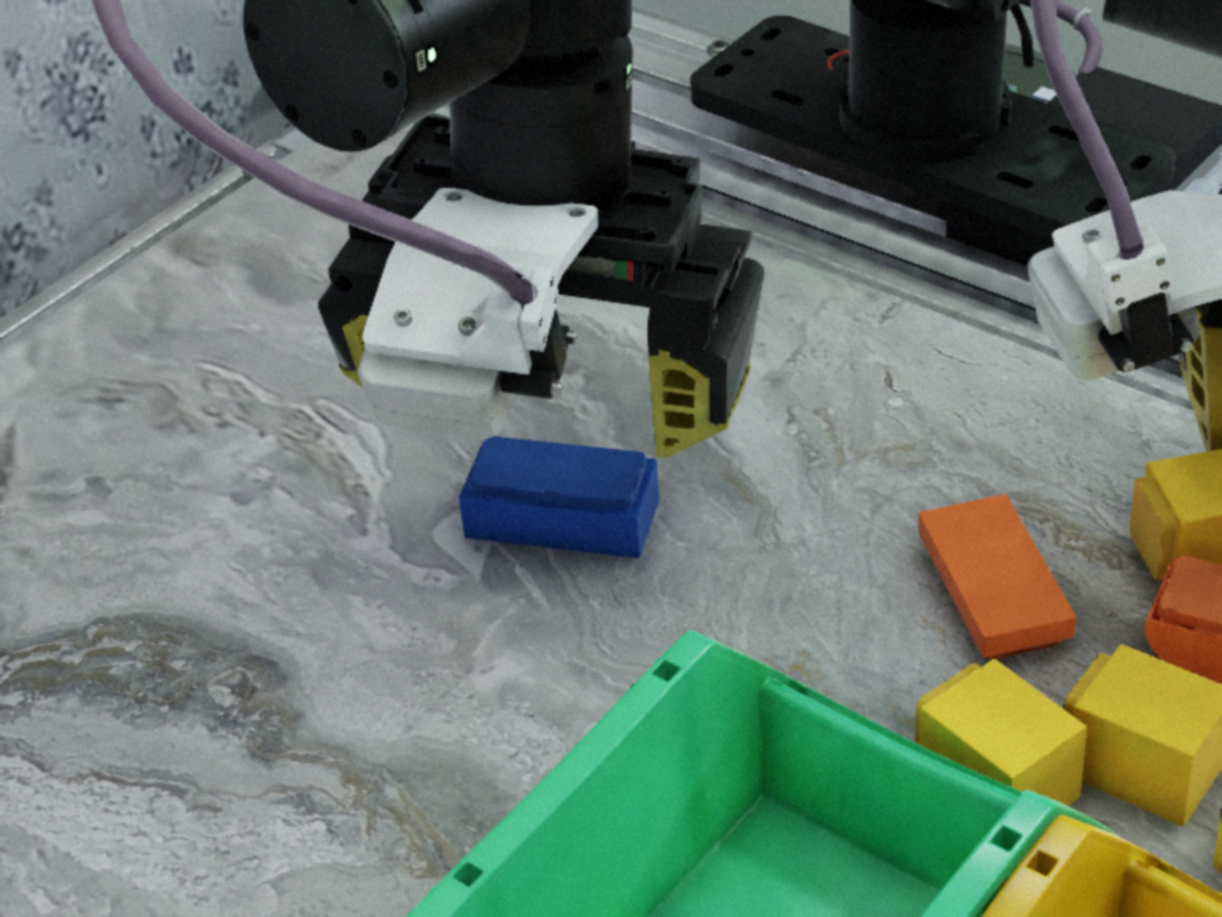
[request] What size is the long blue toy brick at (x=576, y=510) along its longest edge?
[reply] about 6.8 cm
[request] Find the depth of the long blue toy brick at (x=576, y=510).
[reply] about 81.4 cm
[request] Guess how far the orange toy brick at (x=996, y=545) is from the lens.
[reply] about 79.4 cm
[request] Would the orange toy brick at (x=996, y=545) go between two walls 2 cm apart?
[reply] no
